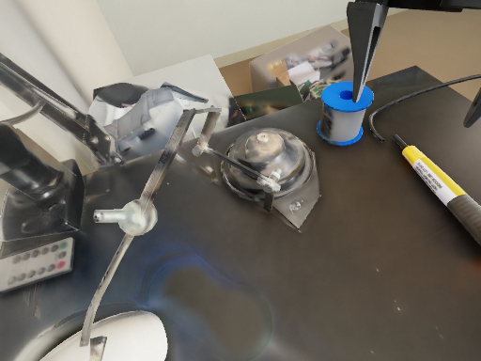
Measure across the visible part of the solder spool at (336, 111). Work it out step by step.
Physical size ~ 4.6 cm
Endpoints: (322, 107), (362, 118)
Apparent size = sqrt((362 - 322)**2 + (118 - 107)**2) = 41 px
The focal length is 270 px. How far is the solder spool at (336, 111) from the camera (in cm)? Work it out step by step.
Depth = focal length * physical size / apparent size = 270 * 4.6 / 41 = 30.3 cm
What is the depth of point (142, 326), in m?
0.211
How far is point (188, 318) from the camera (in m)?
0.232
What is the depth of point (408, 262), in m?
0.235
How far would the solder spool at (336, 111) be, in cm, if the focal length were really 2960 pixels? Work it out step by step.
Depth = focal length * physical size / apparent size = 2960 * 4.6 / 41 = 332.1 cm
